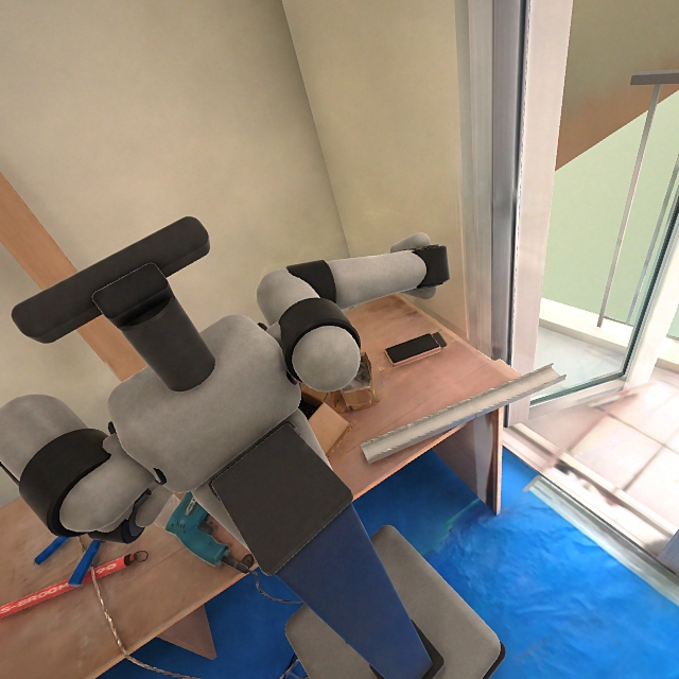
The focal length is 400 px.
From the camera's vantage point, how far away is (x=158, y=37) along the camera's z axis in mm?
1054

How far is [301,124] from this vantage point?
4.508ft

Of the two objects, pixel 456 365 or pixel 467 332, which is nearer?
pixel 456 365

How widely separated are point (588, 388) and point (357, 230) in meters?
1.15

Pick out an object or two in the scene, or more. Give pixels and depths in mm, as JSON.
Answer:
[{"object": "straw broom", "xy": [52, 590], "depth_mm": 930}, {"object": "cardboard box", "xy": [357, 401], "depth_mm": 1061}, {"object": "teal power drill", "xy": [197, 542], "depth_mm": 908}, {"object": "blue handled rivet pliers", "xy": [86, 560], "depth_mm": 946}, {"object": "black topped slab", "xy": [404, 352], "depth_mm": 1216}, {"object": "long silver metal channel", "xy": [544, 380], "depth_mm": 1060}]

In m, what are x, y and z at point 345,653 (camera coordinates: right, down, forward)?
(0.017, 0.902, 1.151)

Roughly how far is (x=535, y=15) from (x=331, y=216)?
0.93 m

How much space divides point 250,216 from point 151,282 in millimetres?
1141

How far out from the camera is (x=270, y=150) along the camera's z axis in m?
1.35

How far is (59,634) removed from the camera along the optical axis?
34.47 inches

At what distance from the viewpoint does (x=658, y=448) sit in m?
1.57

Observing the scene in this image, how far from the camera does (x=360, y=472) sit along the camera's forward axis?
978mm

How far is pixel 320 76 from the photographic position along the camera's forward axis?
1227mm

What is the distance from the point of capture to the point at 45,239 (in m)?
1.02

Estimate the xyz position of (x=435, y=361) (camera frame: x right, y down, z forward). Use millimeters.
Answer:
(286, 65, 1191)

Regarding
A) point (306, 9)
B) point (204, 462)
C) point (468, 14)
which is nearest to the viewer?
point (204, 462)

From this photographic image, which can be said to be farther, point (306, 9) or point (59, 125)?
point (306, 9)

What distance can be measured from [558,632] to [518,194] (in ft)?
4.25
